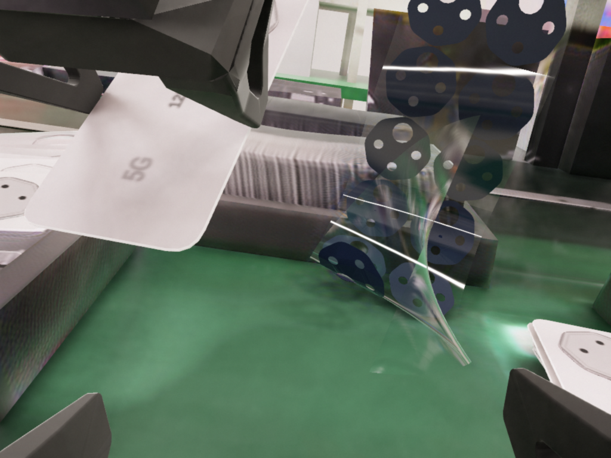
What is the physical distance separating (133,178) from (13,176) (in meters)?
0.249

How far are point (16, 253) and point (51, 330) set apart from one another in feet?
0.220

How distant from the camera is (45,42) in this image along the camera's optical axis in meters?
0.130

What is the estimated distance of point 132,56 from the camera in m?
0.126

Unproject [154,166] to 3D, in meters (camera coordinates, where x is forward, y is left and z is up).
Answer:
(0.198, 0.059, 0.025)

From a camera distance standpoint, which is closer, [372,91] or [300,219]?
[300,219]

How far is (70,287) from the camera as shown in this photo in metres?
0.289

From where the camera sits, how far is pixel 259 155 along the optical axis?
432 mm

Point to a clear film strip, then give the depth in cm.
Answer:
(422, 153), 25.1 cm

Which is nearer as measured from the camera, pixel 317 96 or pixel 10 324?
pixel 10 324

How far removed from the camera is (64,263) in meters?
0.279

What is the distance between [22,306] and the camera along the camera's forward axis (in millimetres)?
237

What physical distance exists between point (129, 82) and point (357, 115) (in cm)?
49.8

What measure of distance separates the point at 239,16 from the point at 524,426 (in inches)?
4.49

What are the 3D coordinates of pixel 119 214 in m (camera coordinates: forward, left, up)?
(0.187, 0.069, 0.005)

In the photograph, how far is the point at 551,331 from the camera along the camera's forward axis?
32.5 cm

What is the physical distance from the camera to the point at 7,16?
0.122m

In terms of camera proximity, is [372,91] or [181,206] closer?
[181,206]
